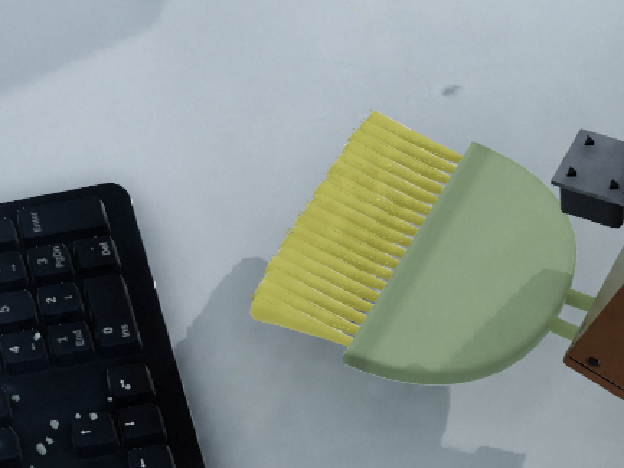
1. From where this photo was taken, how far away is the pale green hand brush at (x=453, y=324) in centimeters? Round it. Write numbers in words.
one hundred fourteen centimetres
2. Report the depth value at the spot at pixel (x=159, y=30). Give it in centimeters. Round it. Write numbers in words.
one hundred thirty-one centimetres
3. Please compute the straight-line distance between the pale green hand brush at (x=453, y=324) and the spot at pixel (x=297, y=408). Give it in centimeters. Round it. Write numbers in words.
nine centimetres
